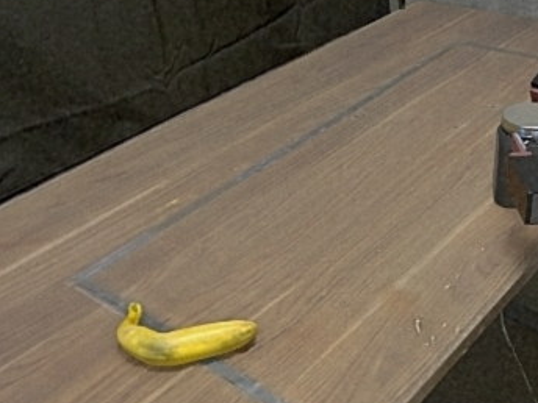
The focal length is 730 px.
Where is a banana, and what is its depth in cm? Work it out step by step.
Pixel: (141, 336)
Opposite edges: (117, 329), (235, 349)
Size in the image = sqrt((235 - 117)^2 + (349 - 329)^2) = 120 px
Physical size ≈ 14.0 cm
Distance = focal length * physical size / size in the image = 730 * 14.0 / 120 = 85.2 cm
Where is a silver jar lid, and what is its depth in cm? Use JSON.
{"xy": [537, 113], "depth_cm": 101.5}
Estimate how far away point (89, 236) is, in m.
1.059
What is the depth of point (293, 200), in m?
1.108
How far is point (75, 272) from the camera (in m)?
0.986
